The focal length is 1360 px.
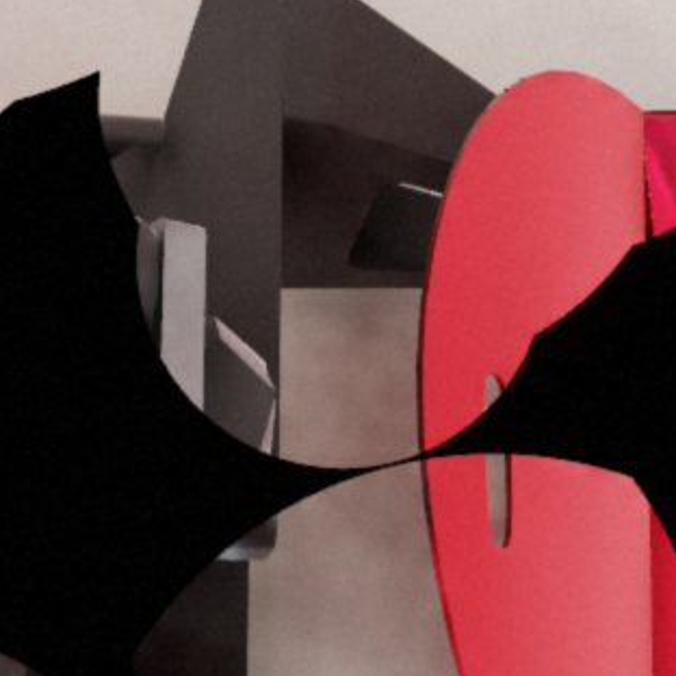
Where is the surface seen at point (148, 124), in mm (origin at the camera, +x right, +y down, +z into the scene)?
(-23, -25, 169)

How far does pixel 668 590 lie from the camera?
0.145m

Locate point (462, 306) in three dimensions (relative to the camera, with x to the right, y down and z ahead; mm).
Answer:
(10, -3, 114)

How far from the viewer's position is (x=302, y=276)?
0.744ft

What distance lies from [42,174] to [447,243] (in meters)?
0.097

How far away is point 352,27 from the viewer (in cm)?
17.5

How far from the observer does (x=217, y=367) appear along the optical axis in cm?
10.1

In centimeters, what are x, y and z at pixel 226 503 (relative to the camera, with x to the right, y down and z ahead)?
(-0.1, 0.2, 1.8)

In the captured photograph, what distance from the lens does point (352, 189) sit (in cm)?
18.9

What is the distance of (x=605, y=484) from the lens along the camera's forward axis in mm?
135

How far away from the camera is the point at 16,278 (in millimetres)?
18

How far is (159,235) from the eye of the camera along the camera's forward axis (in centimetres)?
9.7

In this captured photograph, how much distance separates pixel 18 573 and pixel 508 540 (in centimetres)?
10.0

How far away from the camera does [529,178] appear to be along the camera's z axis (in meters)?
0.129

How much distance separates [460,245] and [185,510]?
3.88 inches
